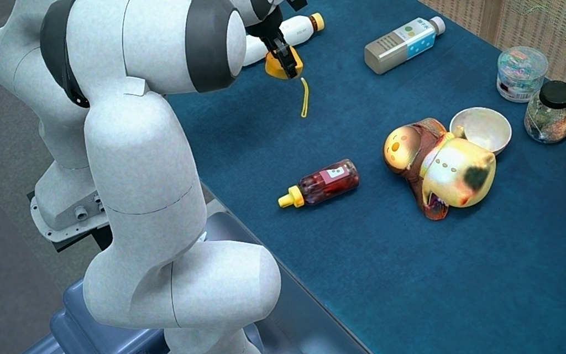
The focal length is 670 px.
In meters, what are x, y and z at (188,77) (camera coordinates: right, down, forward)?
(-0.095, -0.100, 0.682)

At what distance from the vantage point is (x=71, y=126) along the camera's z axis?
3.621ft

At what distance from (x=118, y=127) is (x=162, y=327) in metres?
0.317

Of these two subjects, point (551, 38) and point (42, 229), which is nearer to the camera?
point (42, 229)

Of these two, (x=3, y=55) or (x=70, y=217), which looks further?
(x=70, y=217)

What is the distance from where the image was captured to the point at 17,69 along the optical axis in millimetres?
1101

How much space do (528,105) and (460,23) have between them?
74.9 centimetres

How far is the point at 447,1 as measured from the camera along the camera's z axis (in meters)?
2.059

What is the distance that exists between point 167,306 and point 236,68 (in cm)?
31.7

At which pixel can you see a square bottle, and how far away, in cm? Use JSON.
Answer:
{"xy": [410, 45], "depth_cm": 151.1}

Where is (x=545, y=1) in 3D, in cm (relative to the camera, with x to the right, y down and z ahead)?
(64.8, -43.3, 166.2)

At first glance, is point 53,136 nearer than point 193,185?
No

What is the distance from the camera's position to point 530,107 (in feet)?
4.430

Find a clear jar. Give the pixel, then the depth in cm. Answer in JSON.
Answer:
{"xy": [554, 121], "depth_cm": 132.0}

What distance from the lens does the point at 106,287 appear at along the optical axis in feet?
2.720

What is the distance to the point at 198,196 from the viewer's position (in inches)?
29.71

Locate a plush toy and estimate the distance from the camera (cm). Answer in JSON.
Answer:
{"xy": [446, 163], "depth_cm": 123.5}

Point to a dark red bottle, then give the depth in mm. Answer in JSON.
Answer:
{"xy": [328, 185], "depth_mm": 1301}

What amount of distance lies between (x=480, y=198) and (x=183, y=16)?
2.552 ft

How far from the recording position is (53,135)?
3.865ft

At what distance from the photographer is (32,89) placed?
1.084 metres
